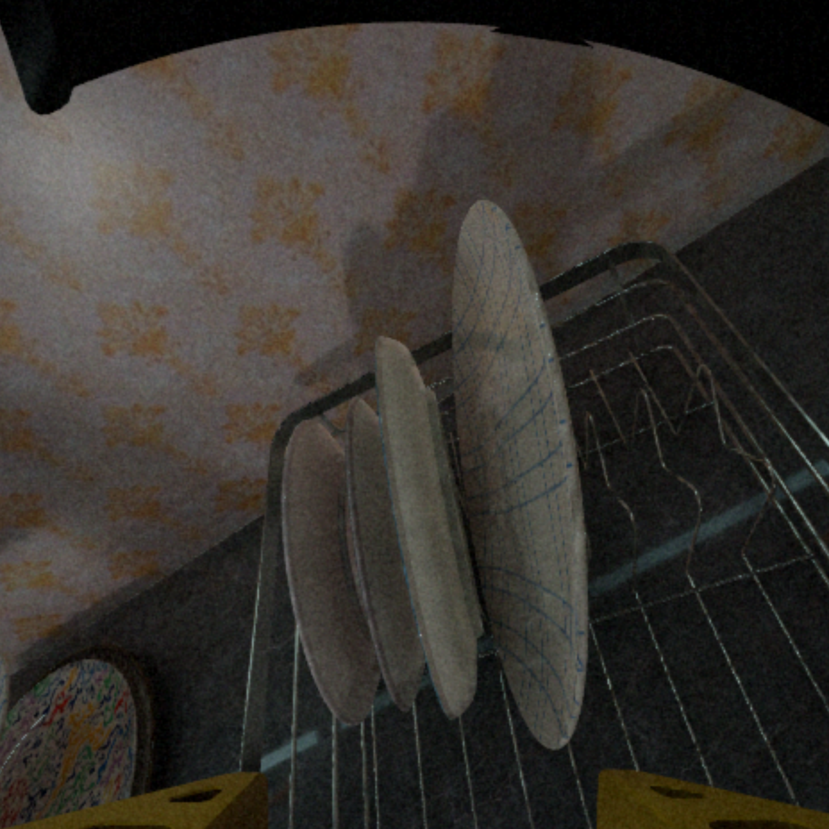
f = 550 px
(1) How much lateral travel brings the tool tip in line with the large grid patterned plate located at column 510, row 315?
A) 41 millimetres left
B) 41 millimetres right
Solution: B
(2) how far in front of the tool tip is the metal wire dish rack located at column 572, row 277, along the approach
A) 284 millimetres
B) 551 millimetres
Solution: A
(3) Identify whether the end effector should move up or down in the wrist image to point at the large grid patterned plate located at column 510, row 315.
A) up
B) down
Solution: A
